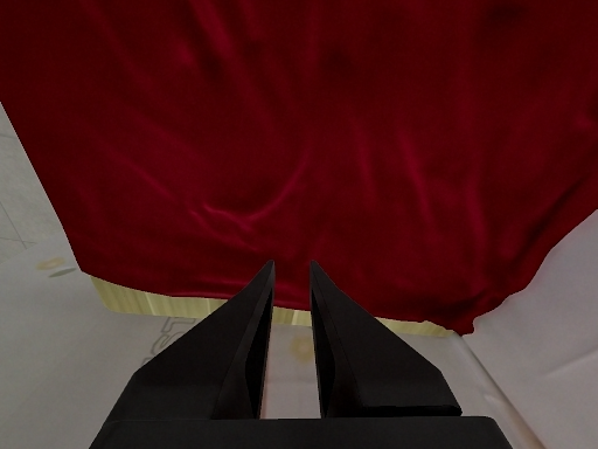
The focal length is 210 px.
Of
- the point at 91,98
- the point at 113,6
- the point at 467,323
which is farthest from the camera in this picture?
the point at 467,323

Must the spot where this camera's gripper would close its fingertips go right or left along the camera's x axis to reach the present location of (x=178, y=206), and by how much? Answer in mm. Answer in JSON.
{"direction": "left", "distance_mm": 140}

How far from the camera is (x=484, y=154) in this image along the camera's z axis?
0.716 ft

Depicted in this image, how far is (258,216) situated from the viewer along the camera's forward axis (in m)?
0.249

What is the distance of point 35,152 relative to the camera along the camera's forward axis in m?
0.214

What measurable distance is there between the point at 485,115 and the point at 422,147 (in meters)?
0.060

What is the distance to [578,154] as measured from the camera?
0.216 metres

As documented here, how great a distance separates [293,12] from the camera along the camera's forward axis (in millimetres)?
162

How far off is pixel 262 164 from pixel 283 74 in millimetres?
82

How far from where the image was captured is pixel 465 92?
0.190 metres

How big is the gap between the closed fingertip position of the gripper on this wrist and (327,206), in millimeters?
144

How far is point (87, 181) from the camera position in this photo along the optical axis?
228mm

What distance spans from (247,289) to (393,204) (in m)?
0.218

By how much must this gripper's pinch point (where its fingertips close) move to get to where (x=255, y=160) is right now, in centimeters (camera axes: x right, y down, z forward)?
(-4.3, -9.2, 10.3)

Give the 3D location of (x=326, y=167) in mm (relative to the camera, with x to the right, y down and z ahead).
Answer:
(30, -61, 225)

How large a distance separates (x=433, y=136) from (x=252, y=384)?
0.251 meters

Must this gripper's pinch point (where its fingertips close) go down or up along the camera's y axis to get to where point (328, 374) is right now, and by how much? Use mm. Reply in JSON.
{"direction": "down", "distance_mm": 36}

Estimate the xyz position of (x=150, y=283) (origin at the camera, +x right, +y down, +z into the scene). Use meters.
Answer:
(-0.207, 0.082, 0.287)

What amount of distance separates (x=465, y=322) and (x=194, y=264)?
1.395 feet

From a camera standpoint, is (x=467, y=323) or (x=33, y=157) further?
(x=467, y=323)

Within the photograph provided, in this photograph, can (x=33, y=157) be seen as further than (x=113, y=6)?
Yes

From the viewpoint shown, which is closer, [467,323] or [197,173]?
[197,173]

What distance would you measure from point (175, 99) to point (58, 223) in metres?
1.497

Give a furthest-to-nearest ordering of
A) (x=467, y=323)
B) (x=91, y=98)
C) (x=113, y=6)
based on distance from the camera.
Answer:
(x=467, y=323)
(x=91, y=98)
(x=113, y=6)

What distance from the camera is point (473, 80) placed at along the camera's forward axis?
185 mm

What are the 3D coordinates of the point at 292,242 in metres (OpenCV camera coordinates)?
(-0.008, 0.024, 0.272)

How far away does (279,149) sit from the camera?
0.214 metres
